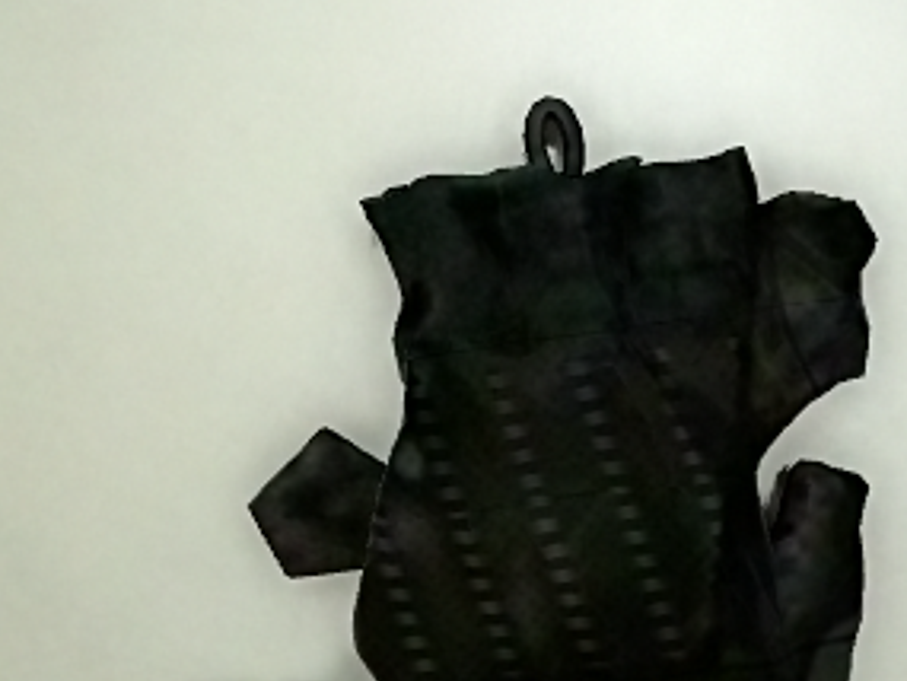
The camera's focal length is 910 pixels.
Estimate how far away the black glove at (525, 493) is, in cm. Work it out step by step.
True size ~ 13.3 cm
Edge pixels: (264, 484), (865, 506)
Size in the image = sqrt((865 - 264)**2 + (506 - 484)**2) = 601 px
Distance = focal length * true size / size in the image = 910 * 13.3 / 601 = 20.1 cm
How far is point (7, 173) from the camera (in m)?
0.198
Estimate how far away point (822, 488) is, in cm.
19.6
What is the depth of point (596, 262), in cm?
18.6
